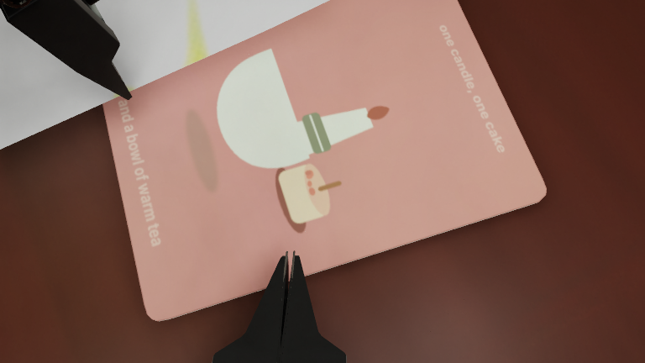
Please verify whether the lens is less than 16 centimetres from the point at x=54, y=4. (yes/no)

Yes

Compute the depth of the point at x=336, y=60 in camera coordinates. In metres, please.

Looks like 0.197 metres.

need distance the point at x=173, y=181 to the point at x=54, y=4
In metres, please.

0.077 metres

